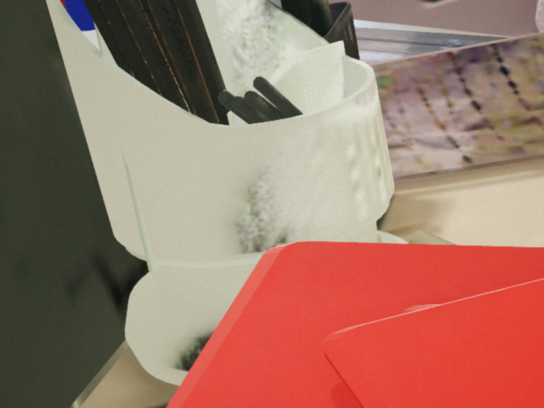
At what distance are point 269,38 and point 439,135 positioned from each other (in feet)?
0.45

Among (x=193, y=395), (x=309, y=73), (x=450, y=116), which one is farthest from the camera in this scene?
(x=450, y=116)

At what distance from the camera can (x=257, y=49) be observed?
0.56m

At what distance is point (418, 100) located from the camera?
0.65 metres

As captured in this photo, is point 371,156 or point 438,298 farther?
point 371,156

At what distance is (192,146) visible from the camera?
452 mm

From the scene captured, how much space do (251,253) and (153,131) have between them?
0.06 m

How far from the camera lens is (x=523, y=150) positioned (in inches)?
25.82

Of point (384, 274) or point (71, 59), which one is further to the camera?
point (71, 59)

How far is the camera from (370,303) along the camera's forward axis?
0.28 metres

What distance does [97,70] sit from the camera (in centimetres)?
46.0

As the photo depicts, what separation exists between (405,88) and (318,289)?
0.38 meters

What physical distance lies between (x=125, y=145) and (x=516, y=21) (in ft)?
1.67

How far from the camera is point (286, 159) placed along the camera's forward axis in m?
0.46

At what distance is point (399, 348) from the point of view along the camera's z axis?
0.784 feet

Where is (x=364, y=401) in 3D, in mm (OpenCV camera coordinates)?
(16, 34, 227)

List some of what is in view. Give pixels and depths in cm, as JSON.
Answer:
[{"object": "ruler", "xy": [412, 35], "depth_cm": 80.0}, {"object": "black pencil", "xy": [165, 88], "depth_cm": 44.9}, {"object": "thin black rod", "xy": [287, 105], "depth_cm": 45.2}]

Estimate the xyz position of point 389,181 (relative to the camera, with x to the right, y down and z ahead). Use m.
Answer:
(0.045, -0.009, 0.504)
